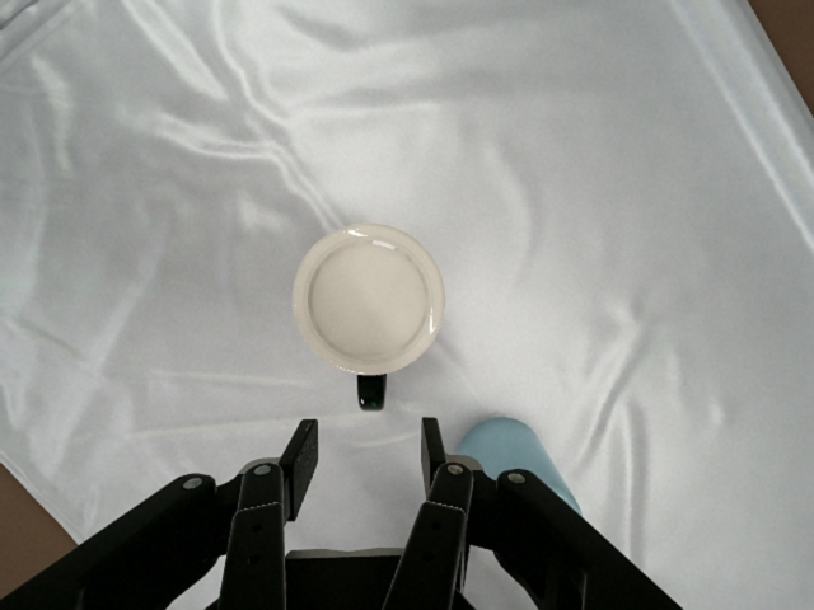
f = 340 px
> Figure out whether pixel column 812, row 403 lies left or right of the hand.
Right.
> How far laterally do the gripper fingers have to travel to be aligned with pixel column 12, row 240? Give it in m. A rough figure will do.
Left: 0.29 meters.
> Relative to where the hand is now, is pixel column 137, row 250 left or right?
Left.
